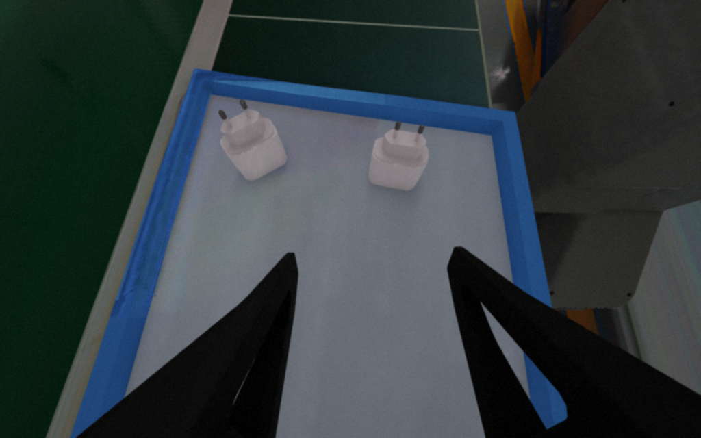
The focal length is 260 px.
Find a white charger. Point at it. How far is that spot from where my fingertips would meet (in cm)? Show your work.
Where the fingertips would meet: at (373, 259), depth ~ 11.1 cm
White charger: at (273, 154), depth ~ 25.0 cm
Forward = object depth - fingertip depth = 25.0 - 11.1 = 13.9 cm
Right of the fingertips ~ -8.4 cm
Down from the fingertips ~ -8.0 cm
Straight-line distance = sqrt(forward**2 + right**2 + down**2) = sqrt(13.9**2 + (-8.4)**2 + (-8.0)**2) = 18.1 cm
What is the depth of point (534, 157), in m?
0.407
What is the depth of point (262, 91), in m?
0.291
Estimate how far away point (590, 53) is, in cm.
31.4
